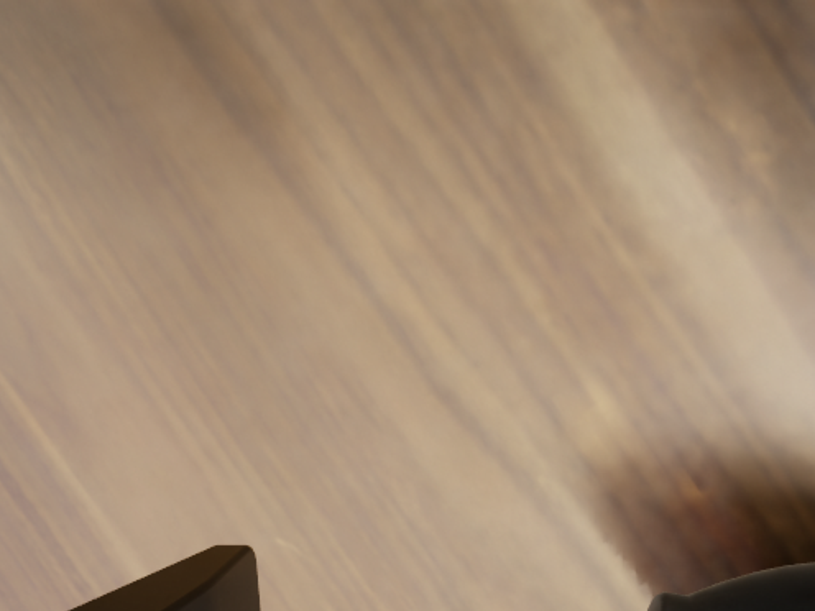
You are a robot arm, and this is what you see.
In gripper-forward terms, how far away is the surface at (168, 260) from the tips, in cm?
11.9
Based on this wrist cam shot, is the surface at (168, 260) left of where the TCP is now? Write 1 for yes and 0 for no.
1
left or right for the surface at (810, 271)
right
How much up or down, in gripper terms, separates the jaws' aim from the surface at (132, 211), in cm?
up 2.8
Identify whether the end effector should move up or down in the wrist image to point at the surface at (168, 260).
up
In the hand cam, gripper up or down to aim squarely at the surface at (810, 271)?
up
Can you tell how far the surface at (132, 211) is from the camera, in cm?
21.9
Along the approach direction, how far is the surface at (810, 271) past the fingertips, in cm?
7.6
